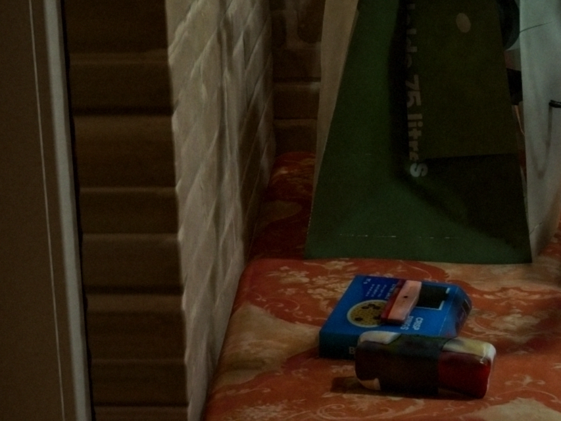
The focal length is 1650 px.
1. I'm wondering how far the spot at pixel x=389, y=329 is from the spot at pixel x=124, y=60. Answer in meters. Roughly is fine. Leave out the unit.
0.5
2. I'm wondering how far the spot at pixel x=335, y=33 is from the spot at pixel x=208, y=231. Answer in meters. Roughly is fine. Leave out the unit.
0.5
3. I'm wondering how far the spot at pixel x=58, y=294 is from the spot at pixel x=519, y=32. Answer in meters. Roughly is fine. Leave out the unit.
0.8
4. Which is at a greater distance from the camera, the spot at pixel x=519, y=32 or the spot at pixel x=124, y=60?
spot at pixel x=519, y=32
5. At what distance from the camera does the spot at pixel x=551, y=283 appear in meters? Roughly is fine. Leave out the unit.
2.1
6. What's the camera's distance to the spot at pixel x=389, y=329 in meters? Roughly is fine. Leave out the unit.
1.9
